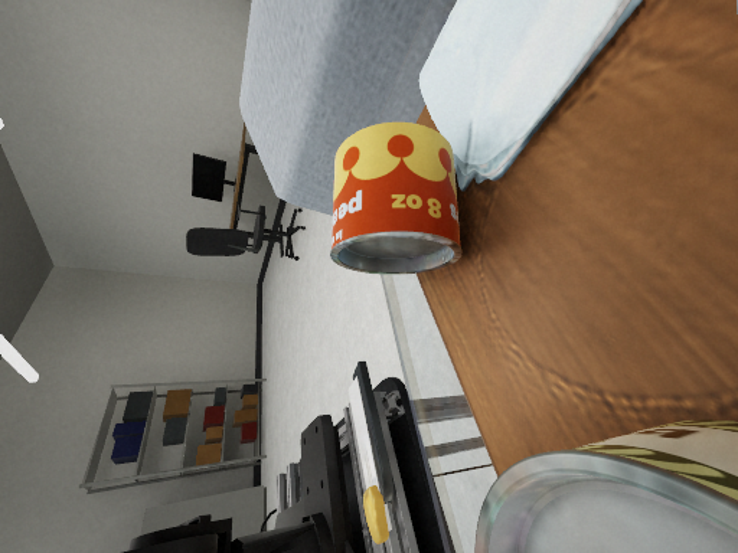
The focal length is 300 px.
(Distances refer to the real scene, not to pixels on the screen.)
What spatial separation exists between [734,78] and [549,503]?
0.379 ft

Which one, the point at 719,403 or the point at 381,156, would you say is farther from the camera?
the point at 381,156

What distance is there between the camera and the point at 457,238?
0.138 m

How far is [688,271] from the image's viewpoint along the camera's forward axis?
8.1 centimetres

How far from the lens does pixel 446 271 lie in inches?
6.61

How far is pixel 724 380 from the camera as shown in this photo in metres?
0.074

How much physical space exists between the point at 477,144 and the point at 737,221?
97 millimetres

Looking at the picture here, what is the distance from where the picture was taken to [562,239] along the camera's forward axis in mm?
112

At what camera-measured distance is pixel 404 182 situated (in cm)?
12.8

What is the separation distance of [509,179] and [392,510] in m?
0.226

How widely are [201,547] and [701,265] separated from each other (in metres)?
0.266

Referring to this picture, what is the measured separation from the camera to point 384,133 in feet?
0.444

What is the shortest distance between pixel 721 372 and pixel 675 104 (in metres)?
0.076

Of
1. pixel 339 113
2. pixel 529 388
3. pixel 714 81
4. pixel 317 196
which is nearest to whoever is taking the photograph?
pixel 714 81

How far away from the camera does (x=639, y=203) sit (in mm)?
93

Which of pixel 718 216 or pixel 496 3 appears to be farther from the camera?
pixel 496 3

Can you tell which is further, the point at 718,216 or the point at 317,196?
the point at 317,196

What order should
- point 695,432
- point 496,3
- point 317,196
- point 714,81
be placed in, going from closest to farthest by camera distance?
point 695,432 < point 714,81 < point 496,3 < point 317,196

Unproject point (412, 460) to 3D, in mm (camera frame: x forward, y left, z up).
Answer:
(240, -36, -149)

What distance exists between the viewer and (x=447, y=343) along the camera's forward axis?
161mm

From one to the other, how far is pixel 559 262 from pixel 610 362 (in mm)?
37

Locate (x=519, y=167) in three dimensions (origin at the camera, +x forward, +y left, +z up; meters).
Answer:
(0.133, -0.067, 0.049)

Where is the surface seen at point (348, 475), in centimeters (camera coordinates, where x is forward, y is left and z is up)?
(33.8, 2.4, -22.7)
